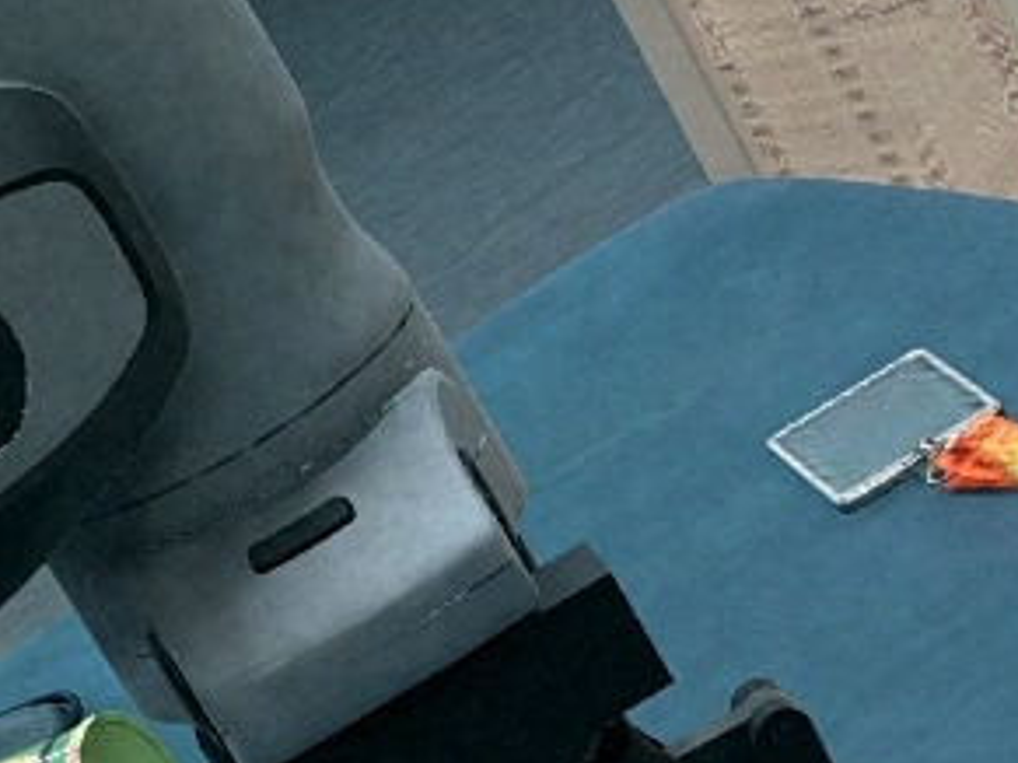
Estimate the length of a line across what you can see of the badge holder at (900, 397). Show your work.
Actual span ≈ 5.6 cm
Edges: (811, 487), (975, 386)
Span in the image = sqrt((975 - 811)^2 + (487 - 386)^2) = 193 px
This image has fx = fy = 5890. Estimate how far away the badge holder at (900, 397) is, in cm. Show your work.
Distance = focal length * actual span / span in the image = 5890 * 5.6 / 193 = 170.9 cm
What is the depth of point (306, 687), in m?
1.066
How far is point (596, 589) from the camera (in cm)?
108.7
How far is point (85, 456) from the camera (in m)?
1.048
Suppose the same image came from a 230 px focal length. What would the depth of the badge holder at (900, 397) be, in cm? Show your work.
Distance = focal length * actual span / span in the image = 230 * 5.6 / 193 = 6.7 cm
